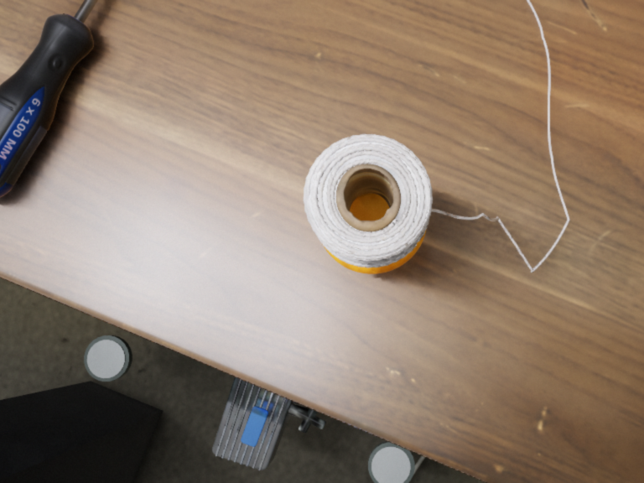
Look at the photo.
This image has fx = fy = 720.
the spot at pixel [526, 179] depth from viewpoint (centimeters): 40.5
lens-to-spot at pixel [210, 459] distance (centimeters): 126.3
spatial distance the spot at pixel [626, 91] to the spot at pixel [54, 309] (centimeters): 113.7
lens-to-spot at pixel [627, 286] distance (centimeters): 39.4
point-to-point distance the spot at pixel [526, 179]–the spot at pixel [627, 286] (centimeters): 8.2
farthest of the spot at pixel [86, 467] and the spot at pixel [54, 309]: spot at pixel [54, 309]
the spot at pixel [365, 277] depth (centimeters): 40.6
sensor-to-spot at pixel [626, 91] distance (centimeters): 40.5
